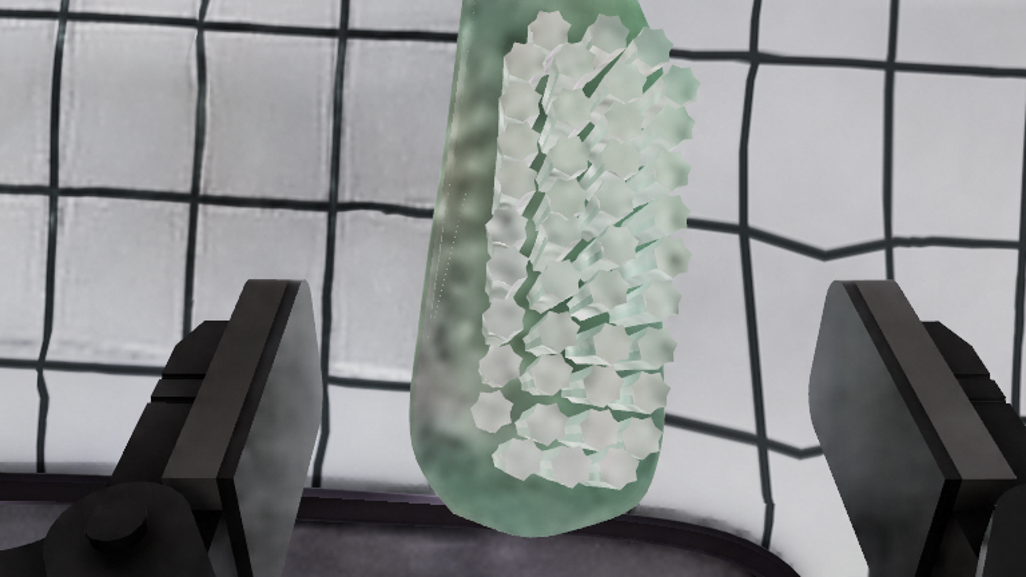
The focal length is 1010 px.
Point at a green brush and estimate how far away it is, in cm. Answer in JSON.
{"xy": [537, 188], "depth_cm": 13.7}
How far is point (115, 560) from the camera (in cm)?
8.3
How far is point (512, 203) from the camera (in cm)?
12.6
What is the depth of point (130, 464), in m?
0.100
